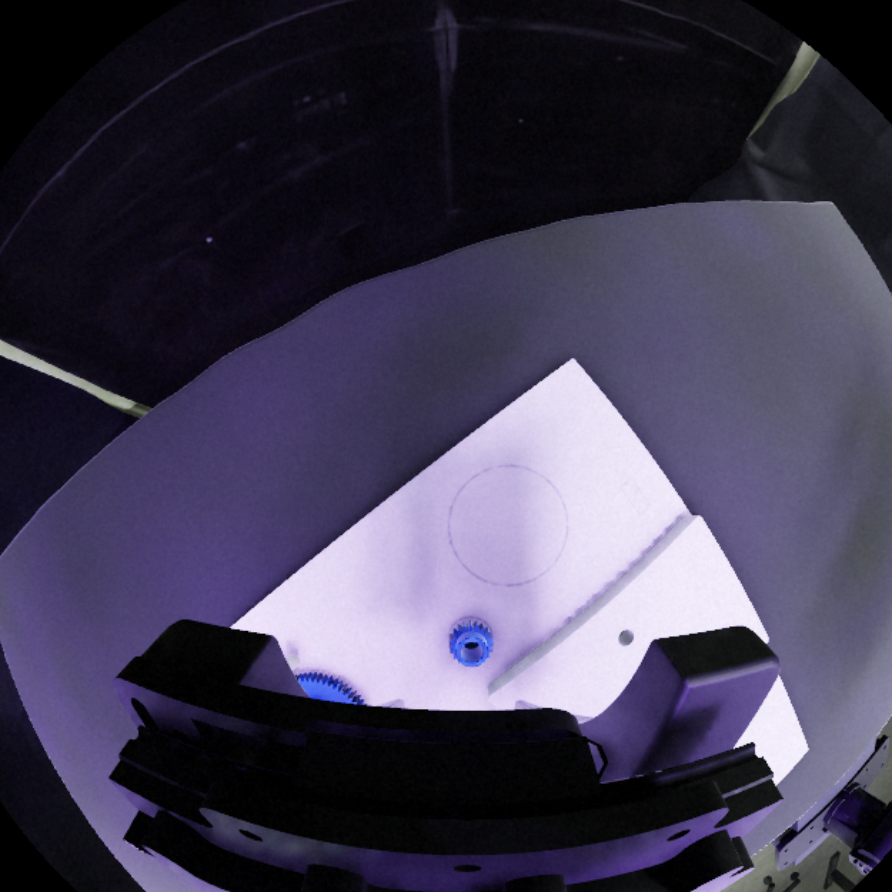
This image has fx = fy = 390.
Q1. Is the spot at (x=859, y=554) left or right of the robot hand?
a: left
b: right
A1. b

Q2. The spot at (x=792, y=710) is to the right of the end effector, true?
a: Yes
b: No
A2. a

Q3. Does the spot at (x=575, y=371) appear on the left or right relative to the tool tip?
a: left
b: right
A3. b

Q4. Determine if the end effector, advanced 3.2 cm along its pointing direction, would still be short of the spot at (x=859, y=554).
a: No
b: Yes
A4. b

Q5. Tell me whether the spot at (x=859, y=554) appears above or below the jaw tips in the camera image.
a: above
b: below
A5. a

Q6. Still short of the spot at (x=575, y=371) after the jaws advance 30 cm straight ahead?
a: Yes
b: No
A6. b

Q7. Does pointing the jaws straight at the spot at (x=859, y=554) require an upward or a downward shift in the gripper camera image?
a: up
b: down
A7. a

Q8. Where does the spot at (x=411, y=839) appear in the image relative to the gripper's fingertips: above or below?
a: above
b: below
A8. b

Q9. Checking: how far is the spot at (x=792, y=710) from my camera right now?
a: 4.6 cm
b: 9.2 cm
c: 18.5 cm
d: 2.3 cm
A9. c

